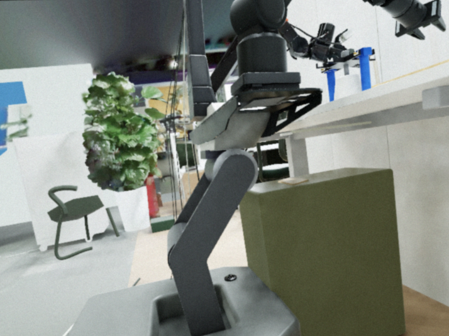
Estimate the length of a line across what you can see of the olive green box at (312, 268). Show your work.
Actual size: about 46.3 cm
Edges: (258, 277), (399, 256)
Apparent size = sqrt((399 - 258)^2 + (277 - 256)^2) = 143 px
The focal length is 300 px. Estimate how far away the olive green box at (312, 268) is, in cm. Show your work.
Distance from the camera = focal length * actual size / apparent size = 300 * 46.3 / 143 = 97.1 cm
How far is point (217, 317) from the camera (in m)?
0.74
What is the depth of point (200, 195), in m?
0.93
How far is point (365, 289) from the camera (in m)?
0.96
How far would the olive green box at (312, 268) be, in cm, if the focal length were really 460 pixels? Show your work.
Distance from the camera = focal length * actual size / apparent size = 460 * 46.3 / 143 = 148.9 cm
